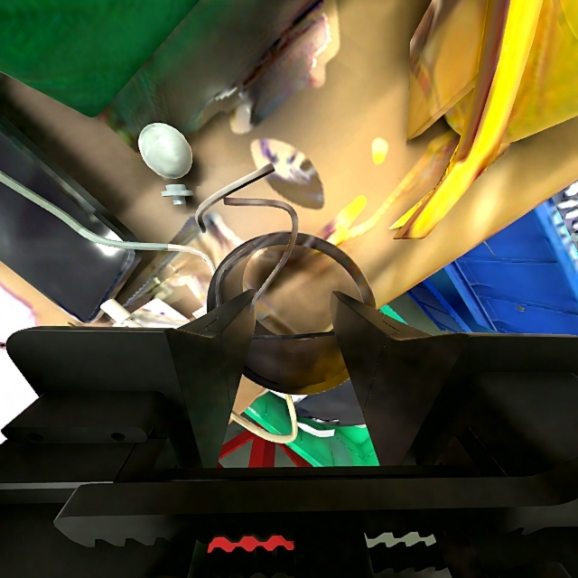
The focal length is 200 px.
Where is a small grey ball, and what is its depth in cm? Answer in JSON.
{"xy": [166, 160], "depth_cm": 11.1}
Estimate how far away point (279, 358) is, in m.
0.12
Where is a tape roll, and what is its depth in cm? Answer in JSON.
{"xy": [226, 276], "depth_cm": 9.2}
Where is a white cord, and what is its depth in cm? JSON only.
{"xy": [11, 182], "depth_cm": 8.8}
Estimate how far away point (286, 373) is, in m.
0.11
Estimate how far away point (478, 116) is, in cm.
7.5
